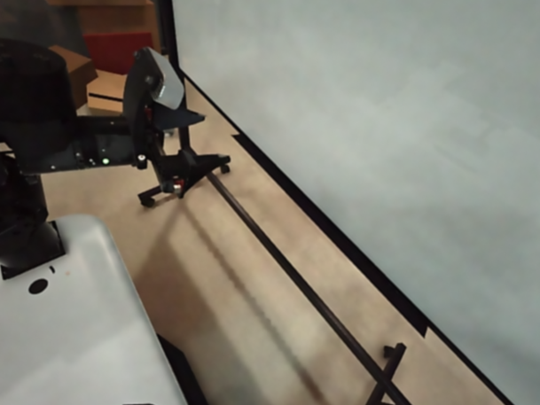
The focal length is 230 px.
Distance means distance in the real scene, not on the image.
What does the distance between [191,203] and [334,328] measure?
2.893 feet

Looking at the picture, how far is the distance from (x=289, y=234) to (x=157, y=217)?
67.9cm

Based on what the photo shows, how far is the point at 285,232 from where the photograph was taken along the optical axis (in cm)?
125.9

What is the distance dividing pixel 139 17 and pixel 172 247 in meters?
1.70

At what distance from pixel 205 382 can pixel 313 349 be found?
1.389 ft

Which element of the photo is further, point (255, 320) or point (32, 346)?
point (255, 320)

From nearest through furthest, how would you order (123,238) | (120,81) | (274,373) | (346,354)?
(274,373)
(346,354)
(123,238)
(120,81)

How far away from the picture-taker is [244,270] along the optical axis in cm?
110.2

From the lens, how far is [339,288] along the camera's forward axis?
1.15 m

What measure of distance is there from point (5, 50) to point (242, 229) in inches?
42.54

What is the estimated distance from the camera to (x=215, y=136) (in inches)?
61.80

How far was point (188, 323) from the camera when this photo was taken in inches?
37.16

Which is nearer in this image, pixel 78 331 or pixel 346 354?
pixel 78 331

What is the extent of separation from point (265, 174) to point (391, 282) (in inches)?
42.71

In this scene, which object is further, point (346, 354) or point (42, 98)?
point (346, 354)

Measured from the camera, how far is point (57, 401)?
25.4 cm

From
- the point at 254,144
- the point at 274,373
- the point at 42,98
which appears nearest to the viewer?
the point at 42,98

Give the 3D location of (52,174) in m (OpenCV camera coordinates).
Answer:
(-1.102, -0.148, 1.169)

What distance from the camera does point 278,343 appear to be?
97.2cm

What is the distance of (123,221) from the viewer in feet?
3.65

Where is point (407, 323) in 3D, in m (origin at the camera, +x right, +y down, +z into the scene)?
(0.646, 0.560, 1.126)

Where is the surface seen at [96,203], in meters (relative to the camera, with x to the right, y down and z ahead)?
(-0.846, 0.000, 1.132)

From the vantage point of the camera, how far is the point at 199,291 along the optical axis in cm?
101.5
